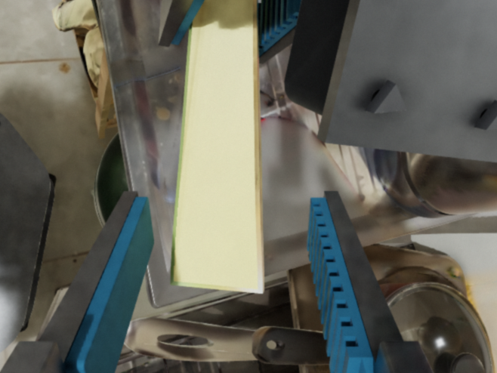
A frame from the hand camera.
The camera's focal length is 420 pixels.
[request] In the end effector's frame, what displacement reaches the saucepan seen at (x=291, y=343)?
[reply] 1.8 inches right, 10.5 inches down and 6.7 inches forward
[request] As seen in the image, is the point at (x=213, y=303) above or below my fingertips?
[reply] Below
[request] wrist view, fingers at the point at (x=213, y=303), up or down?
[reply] Down
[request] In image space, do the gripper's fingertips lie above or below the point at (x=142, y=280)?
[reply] Above
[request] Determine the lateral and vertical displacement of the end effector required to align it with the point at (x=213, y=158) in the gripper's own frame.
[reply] 0.2 inches left and 0.4 inches up
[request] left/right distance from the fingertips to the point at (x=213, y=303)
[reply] 1.5 inches left
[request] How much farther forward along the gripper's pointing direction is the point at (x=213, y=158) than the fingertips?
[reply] 0.5 inches
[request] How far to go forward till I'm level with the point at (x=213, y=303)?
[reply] 11.3 inches
